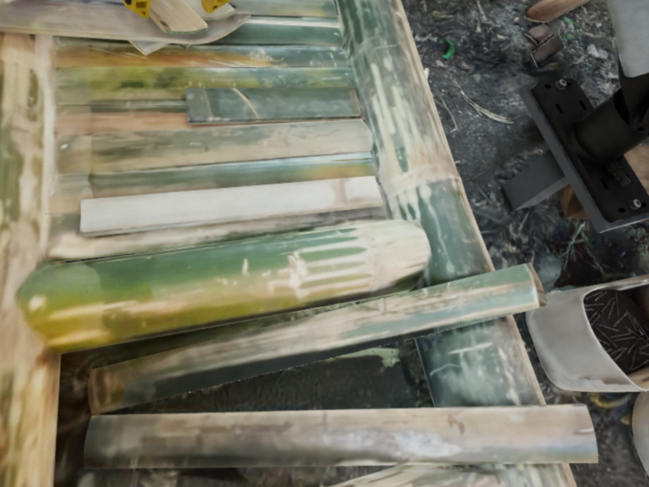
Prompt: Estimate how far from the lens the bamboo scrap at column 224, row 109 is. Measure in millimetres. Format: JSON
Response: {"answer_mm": 453}

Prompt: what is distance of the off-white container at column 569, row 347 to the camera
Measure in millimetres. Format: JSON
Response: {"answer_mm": 443}

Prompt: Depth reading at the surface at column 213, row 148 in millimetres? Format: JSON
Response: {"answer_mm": 441}

